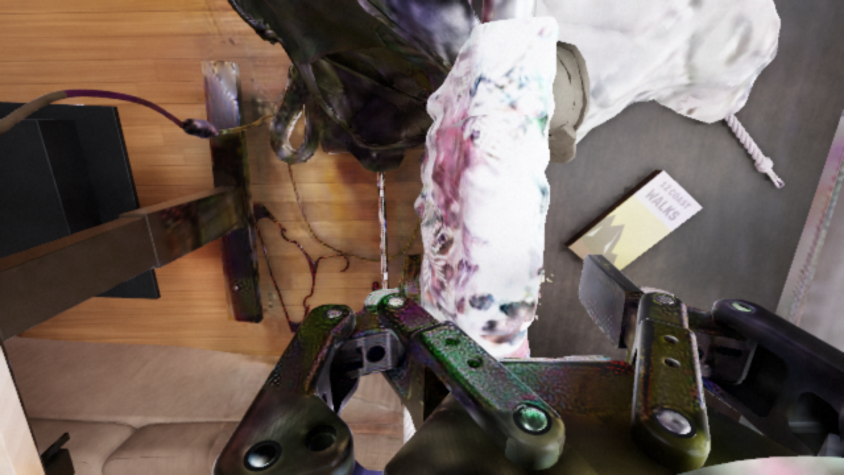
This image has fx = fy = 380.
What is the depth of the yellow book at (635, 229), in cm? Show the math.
Physical size ≈ 9.0 cm
Edges: (614, 202), (649, 246)
Size in the image = sqrt((649 - 614)^2 + (246 - 202)^2) = 56 px
Distance = focal length * physical size / size in the image = 380 * 9.0 / 56 = 61.1 cm
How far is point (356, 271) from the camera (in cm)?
110.7
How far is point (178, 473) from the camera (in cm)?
76.8
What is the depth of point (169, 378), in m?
1.03
